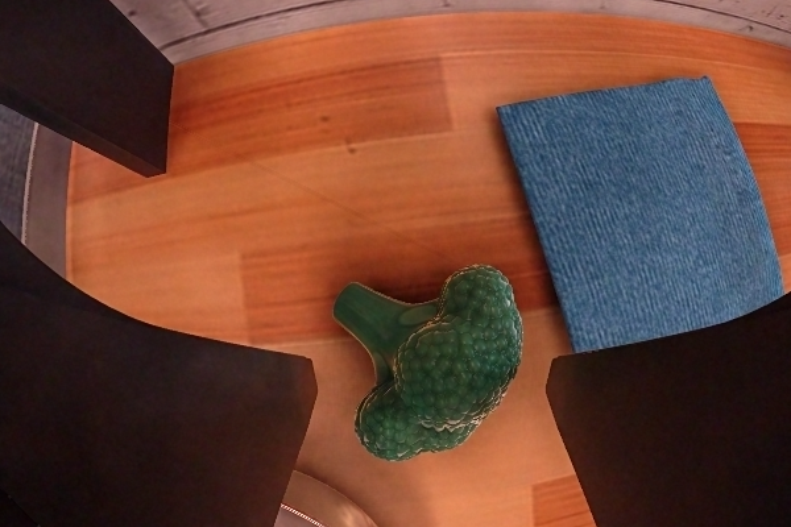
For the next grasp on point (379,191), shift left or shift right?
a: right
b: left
b: left
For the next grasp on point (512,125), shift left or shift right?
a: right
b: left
a: right
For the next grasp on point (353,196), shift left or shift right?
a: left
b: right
a: left
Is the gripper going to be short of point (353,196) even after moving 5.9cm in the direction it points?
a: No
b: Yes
a: No
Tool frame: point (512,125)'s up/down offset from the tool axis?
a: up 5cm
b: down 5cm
a: up 5cm
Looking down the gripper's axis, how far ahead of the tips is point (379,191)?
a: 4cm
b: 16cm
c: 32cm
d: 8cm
a: 4cm
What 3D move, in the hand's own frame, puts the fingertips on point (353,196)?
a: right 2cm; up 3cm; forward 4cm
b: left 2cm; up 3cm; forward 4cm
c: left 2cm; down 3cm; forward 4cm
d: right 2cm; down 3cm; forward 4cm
b: left 2cm; up 3cm; forward 4cm
